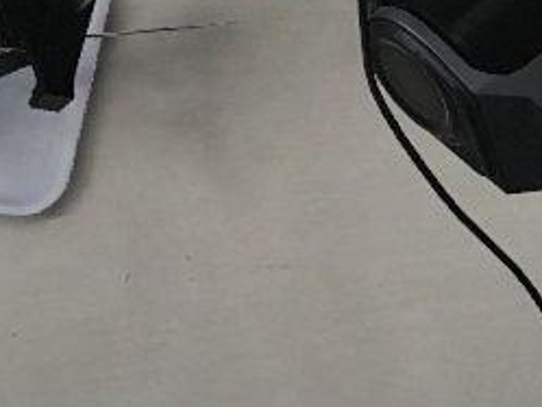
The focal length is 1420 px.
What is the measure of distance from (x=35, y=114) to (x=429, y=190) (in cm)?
26.5

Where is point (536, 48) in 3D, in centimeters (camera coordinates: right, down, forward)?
(10.4, -6.0, 55.1)

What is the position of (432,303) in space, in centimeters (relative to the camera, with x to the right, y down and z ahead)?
(10.2, 6.4, 90.3)

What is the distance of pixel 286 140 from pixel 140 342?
0.551 feet

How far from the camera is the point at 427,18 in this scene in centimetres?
54.2

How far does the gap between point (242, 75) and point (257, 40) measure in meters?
0.029

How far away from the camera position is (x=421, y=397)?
0.878 m

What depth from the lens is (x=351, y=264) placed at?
91.2 cm

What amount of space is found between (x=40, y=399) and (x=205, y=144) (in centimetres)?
19.9

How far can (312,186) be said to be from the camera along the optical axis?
93.4 centimetres

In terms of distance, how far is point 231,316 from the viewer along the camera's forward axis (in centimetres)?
89.7

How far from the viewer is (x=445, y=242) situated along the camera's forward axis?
3.017 feet

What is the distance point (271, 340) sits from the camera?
2.923ft

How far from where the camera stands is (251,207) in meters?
0.927

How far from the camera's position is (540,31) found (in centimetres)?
54.9

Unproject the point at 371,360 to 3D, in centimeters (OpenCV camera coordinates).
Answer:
(6.2, 9.7, 88.7)

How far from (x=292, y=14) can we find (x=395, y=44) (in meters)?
0.445
